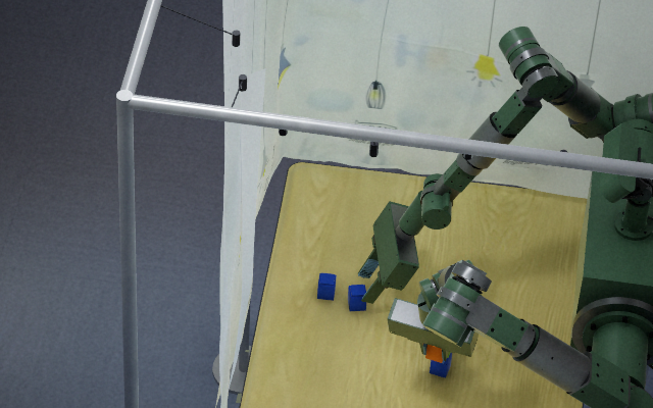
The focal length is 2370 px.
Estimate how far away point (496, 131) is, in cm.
413.5
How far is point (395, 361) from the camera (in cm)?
443.2
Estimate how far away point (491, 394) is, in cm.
438.7
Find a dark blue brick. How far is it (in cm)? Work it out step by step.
Position in the image: (355, 296)
Endpoints: (357, 284), (357, 311)
Size in the image = 311 − 284 = 27 px
Physical size ≈ 5.1 cm
Depth = focal length × physical size ÷ size in the image = 2370 × 5.1 ÷ 27 = 447.7 cm
